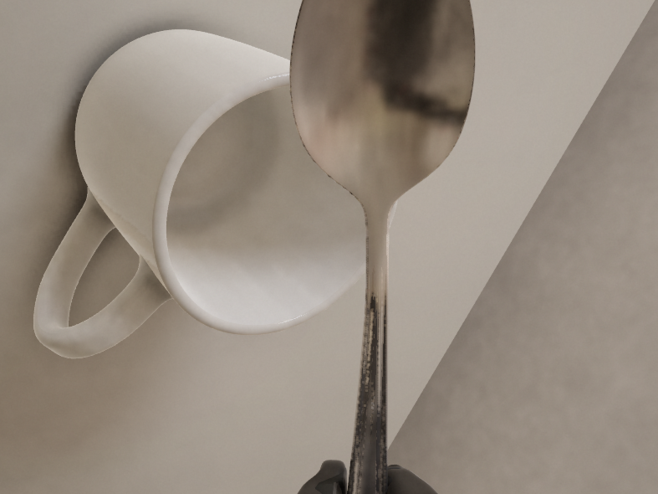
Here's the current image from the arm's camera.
How far into the scene is the silver spoon at pixel [395, 74], counting from the camera?
A. 11cm B. 21cm
A
The silver spoon at pixel [395, 74] and pixel [163, 53]: distance?
A. 11cm B. 17cm
A
Looking at this photo, is the white mug at pixel [193, 184] or pixel [163, 53] farther from where the picture was taken?
A. the white mug at pixel [193, 184] B. pixel [163, 53]
A
